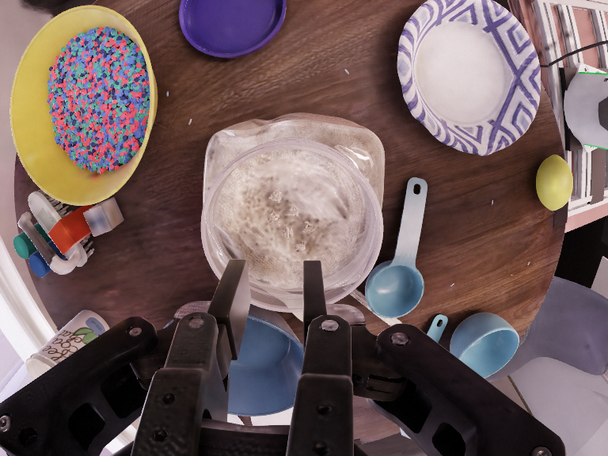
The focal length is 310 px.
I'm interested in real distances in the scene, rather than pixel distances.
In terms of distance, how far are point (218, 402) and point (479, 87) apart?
318 mm

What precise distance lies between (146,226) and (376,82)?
0.896 feet

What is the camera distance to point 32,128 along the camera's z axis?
21.5 cm

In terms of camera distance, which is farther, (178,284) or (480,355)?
(480,355)

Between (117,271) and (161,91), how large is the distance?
22.0 cm

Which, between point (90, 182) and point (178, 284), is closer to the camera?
point (90, 182)

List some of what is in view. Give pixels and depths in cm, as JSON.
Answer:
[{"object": "small blue measuring cup", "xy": [383, 295], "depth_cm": 32.6}, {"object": "small cube", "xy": [104, 223], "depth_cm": 27.3}, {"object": "yellow bowl", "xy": [77, 181], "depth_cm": 24.2}]

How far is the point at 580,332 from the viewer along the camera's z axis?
40.56 inches

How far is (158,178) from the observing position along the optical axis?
28.5cm

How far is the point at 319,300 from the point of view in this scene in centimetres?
9.7

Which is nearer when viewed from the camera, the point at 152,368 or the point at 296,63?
the point at 152,368

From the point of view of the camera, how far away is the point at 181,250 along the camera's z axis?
0.316 m

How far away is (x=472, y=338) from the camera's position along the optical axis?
0.304 meters

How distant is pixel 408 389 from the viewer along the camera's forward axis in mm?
83

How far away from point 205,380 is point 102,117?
0.277 metres

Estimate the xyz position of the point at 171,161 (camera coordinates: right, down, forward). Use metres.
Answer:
(-0.129, -0.064, 0.279)

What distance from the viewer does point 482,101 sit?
25.1 centimetres

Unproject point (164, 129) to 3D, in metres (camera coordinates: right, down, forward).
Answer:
(-0.134, -0.094, 0.266)
